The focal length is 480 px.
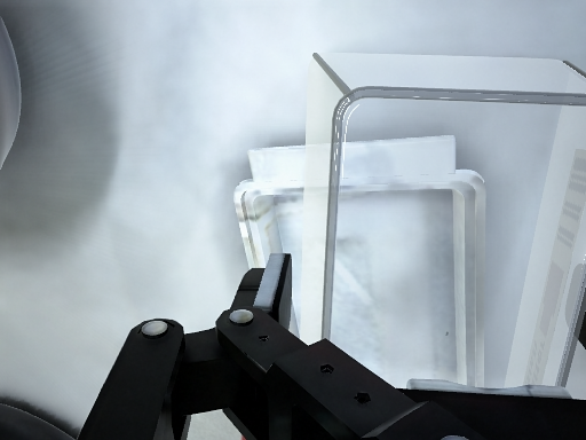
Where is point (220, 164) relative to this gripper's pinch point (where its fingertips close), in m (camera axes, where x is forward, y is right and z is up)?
(0.055, -0.076, 0.041)

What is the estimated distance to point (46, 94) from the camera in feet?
0.749

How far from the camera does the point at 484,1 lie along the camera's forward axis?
0.536ft

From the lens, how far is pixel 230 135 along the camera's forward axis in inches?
8.34

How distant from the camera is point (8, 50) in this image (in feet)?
0.672

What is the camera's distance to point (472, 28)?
0.551 feet

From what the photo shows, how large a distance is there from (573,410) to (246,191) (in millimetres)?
144

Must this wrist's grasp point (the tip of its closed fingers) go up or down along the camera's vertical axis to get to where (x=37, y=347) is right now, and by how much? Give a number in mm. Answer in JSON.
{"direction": "down", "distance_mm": 68}

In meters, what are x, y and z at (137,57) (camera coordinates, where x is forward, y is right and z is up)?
(0.207, -0.066, 0.069)

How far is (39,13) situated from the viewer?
210 millimetres

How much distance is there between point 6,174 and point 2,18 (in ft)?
0.266

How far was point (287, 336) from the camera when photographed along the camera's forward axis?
0.104m

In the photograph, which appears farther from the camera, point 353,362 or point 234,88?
point 234,88

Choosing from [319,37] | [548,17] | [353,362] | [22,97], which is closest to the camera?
[353,362]

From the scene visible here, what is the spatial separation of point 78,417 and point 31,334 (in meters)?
0.074

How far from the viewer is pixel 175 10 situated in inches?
7.62

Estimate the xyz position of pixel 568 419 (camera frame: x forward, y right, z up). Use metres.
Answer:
(0.083, 0.047, -0.034)

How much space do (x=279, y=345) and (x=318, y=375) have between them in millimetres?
18

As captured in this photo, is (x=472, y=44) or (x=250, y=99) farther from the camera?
(x=250, y=99)

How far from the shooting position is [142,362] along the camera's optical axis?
96 mm

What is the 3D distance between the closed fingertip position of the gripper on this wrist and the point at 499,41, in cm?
8.3

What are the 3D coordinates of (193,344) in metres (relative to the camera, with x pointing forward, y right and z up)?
(0.110, -0.022, -0.028)

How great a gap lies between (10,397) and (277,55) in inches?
12.81

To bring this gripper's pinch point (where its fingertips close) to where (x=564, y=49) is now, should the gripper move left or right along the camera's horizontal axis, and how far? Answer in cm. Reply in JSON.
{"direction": "right", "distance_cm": 4.9}

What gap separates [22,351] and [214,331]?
0.901 ft

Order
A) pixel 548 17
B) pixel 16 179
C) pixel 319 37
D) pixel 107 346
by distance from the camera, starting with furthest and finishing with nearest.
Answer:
1. pixel 107 346
2. pixel 16 179
3. pixel 319 37
4. pixel 548 17

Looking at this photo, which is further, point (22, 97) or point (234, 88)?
point (22, 97)
